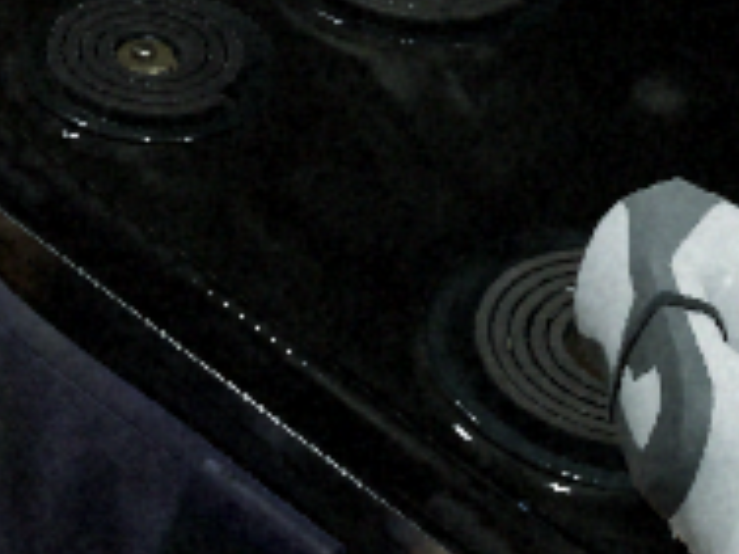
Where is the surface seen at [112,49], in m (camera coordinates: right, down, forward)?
(-0.186, -0.165, 1.947)

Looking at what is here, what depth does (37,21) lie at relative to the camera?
6.274 feet

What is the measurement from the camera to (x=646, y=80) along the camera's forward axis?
195.1cm

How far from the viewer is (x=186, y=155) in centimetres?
182.4

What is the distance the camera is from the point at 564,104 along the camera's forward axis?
1.917 meters

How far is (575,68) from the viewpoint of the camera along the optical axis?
6.405 ft

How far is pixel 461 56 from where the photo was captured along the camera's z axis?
194.7 centimetres

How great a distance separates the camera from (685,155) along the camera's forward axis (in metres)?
1.887

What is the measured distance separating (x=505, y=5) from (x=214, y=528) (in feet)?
1.678

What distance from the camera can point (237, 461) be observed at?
1754 mm

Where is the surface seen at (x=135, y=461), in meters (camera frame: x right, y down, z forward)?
(-0.148, 0.117, 1.711)

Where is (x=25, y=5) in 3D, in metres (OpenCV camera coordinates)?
(-0.248, -0.195, 1.935)

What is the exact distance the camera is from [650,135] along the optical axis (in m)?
1.900
